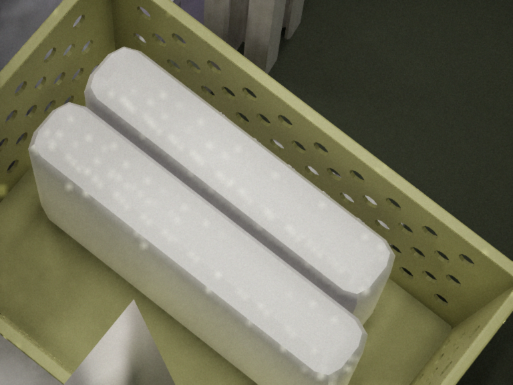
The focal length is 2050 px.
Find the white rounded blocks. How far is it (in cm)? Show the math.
Pixel: (166, 175)
Edges: (57, 108), (365, 345)
Size in the image = sqrt((365 - 57)^2 + (345 - 108)^2) = 389 px
Real size ≈ 17.9 cm
Depth = focal length * real size / size in the image = 2050 * 17.9 / 389 = 94.3 cm
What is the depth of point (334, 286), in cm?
94.4
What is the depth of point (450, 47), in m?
1.105
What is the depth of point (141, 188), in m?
0.937
